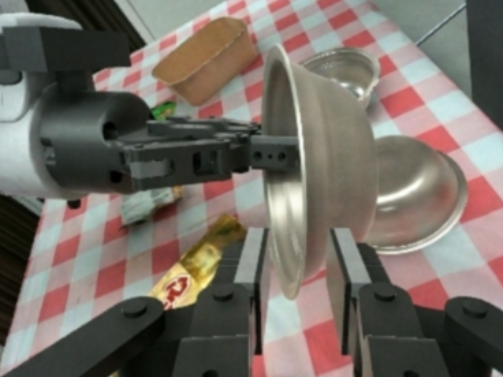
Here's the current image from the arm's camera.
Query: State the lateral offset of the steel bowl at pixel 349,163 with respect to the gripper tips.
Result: Right: 23 millimeters
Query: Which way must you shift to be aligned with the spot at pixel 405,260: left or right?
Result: Right
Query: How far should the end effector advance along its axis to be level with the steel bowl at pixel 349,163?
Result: 52 millimeters
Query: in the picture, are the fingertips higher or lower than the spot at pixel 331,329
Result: Higher
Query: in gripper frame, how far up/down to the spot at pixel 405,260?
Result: Down: 105 millimeters
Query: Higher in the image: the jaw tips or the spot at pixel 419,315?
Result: The jaw tips
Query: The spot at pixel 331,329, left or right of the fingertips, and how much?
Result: Right: 32 millimeters
